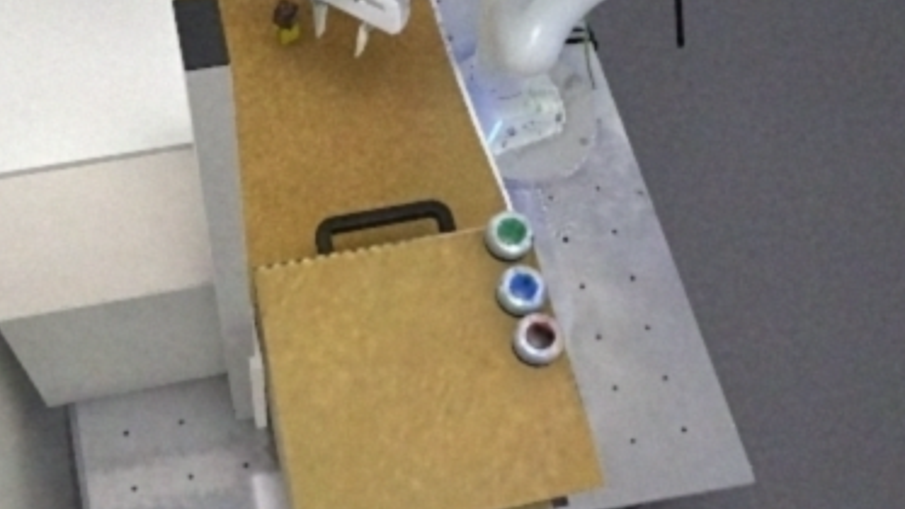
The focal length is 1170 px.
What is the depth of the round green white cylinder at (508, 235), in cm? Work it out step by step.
Physical size ≈ 7.4 cm
Edges: (508, 211), (508, 261)
Size in pixels = 261 − 211 = 50 px
Depth = focal length × physical size / size in pixels = 1170 × 7.4 / 50 = 173.2 cm
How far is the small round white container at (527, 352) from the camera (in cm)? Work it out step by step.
Physical size ≈ 7.3 cm
Edges: (519, 358), (555, 322)
Size in pixels = √((555 − 519)² + (358 − 322)²) = 51 px
Depth = focal length × physical size / size in pixels = 1170 × 7.3 / 51 = 167.5 cm
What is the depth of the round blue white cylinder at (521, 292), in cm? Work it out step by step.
Physical size ≈ 7.5 cm
Edges: (494, 292), (547, 292)
Size in pixels = 547 − 494 = 53 px
Depth = focal length × physical size / size in pixels = 1170 × 7.5 / 53 = 165.6 cm
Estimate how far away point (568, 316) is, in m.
2.141
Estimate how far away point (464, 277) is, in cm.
171.7
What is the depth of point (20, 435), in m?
2.024
